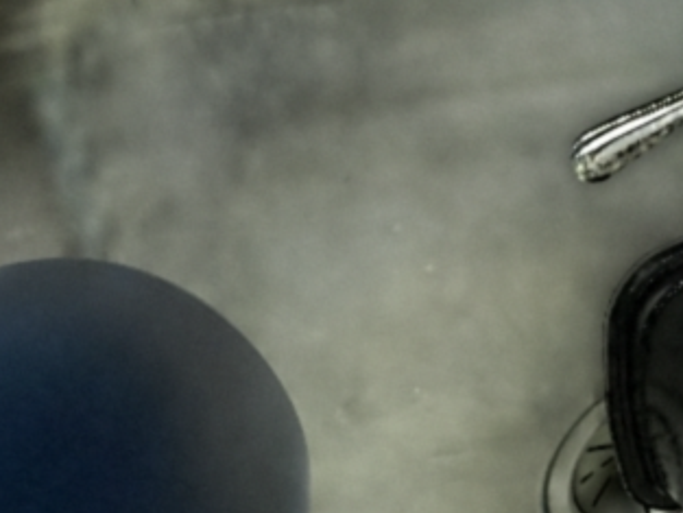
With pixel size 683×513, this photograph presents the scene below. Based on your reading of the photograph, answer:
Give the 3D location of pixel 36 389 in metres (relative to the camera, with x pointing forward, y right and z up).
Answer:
(0.083, -0.036, -0.016)

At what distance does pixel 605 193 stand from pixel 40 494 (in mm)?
269

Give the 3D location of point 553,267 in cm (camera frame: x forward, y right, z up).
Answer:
(30.2, 8.8, -0.5)

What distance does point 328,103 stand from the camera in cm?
27.5

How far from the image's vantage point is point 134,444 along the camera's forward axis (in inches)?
3.26

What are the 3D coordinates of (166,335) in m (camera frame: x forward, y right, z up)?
(0.111, -0.027, -0.012)

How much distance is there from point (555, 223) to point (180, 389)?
0.226 meters

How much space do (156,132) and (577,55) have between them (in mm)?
166

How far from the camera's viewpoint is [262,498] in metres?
0.097

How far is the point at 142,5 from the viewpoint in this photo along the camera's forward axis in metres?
0.257

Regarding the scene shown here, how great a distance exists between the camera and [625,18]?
270 millimetres

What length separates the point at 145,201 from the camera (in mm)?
283

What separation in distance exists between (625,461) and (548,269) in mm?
113

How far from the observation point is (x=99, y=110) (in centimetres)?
27.0

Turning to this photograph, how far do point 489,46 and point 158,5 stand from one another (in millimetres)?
125

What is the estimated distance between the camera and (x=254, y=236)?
290 millimetres

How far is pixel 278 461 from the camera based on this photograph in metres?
0.111
